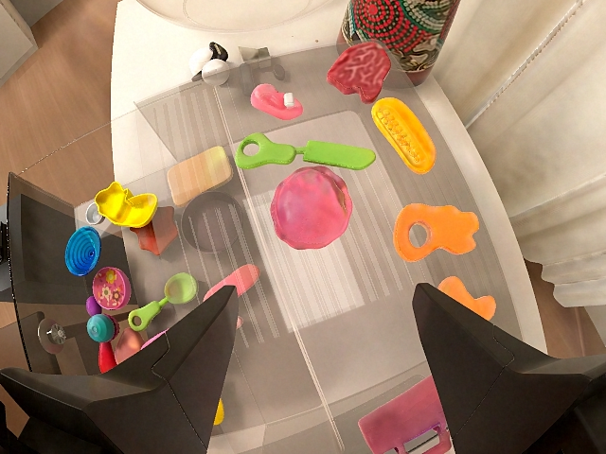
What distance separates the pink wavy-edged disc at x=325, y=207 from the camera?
Roughly 181 mm.
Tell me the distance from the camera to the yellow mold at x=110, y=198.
Roughly 300 mm.
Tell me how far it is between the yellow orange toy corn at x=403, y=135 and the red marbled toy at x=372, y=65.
Roughly 69 mm.
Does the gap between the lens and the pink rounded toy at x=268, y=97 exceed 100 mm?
Yes.
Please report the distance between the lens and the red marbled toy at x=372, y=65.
Roughly 219 mm.
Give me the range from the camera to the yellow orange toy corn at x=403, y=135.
Roughly 208 mm.
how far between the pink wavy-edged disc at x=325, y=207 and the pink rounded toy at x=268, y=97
Roughly 94 mm.
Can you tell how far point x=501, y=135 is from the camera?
Roughly 592 mm.
